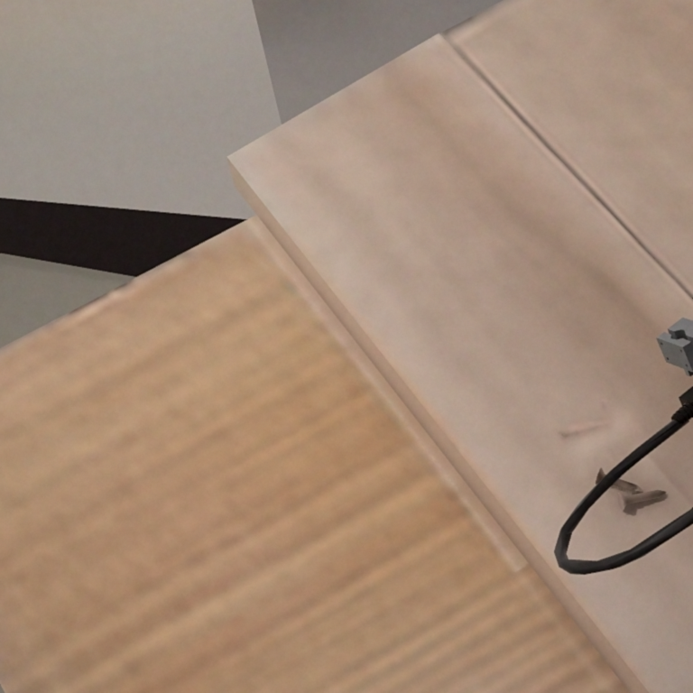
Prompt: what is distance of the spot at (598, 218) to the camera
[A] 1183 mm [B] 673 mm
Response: [A] 1183 mm

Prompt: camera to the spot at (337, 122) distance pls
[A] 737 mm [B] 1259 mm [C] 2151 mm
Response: [B] 1259 mm

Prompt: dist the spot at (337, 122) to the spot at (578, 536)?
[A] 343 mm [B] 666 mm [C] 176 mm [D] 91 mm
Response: [A] 343 mm

